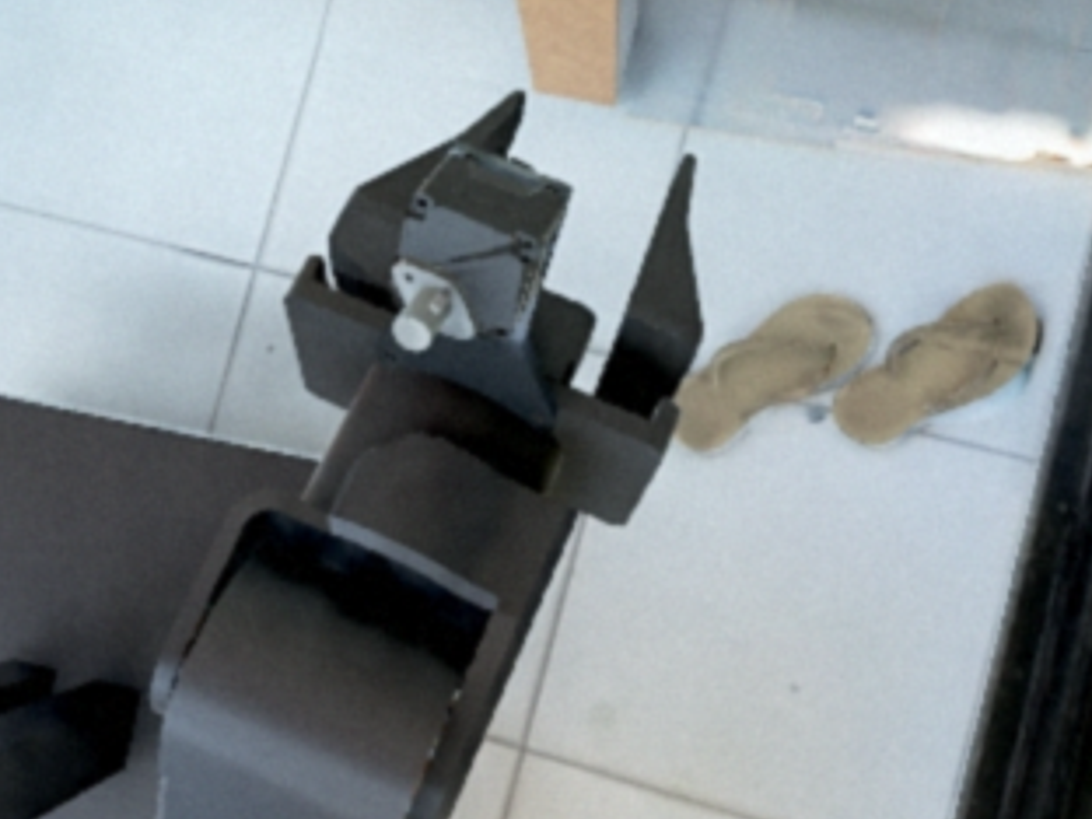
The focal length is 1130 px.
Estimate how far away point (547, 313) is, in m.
0.28
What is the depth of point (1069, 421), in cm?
126.6
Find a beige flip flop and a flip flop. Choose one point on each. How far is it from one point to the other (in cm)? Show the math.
Beige flip flop: pixel (740, 390), depth ≈ 131.9 cm
Flip flop: pixel (974, 351), depth ≈ 128.5 cm
Offset across the image ≈ 26.2 cm
Depth offset = 131.9 − 128.5 = 3.4 cm
Distance = √(offset across the image² + depth offset²) = √(26.2² + 3.4²) = 26.4 cm
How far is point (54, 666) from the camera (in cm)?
115.9
